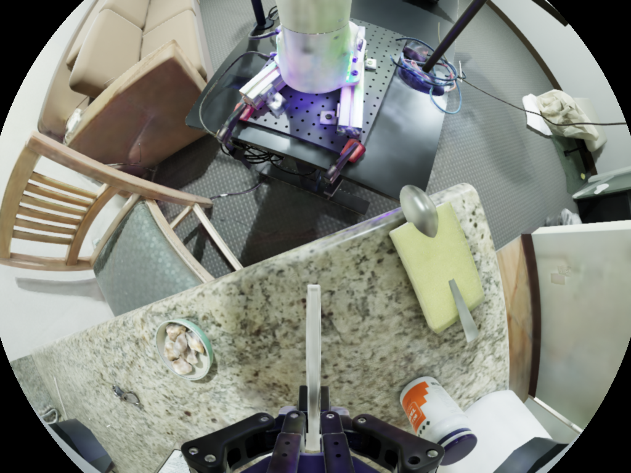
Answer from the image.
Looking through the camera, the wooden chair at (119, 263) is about 21.3 inches away.
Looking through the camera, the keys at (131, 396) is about 8.1 inches away.
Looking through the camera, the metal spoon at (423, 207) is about 7.3 inches away.
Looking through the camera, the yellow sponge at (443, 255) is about 7.5 inches away.
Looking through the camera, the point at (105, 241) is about 23.3 inches away.
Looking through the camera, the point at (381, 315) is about 8.3 inches away.
